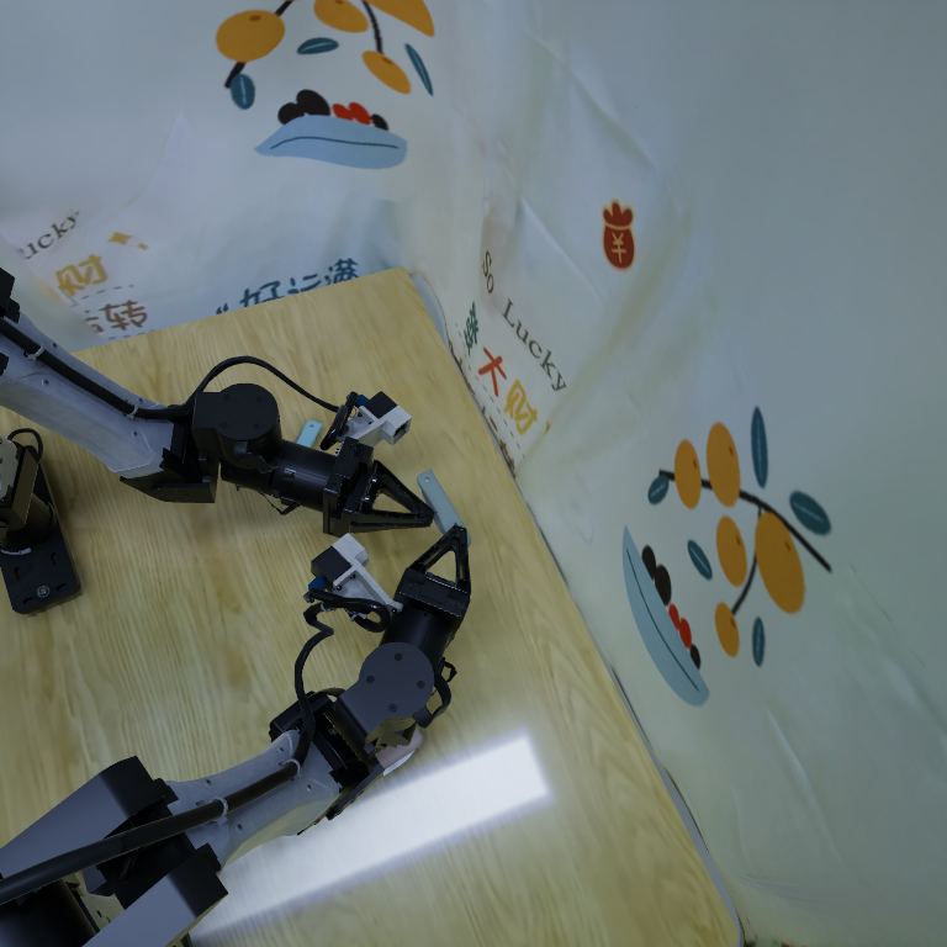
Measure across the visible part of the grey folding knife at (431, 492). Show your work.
True span: about 6.4 cm
Opposite edges: (420, 473), (451, 526)
Span in the image = sqrt((451 - 420)^2 + (526 - 473)^2) = 61 px
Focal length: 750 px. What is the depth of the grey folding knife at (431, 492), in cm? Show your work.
Distance = focal length * true span / span in the image = 750 * 6.4 / 61 = 78.7 cm
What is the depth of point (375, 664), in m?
0.562
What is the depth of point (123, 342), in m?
0.993
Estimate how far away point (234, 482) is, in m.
0.719
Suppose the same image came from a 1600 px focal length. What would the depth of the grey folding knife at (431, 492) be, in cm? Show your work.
Distance = focal length * true span / span in the image = 1600 * 6.4 / 61 = 167.9 cm
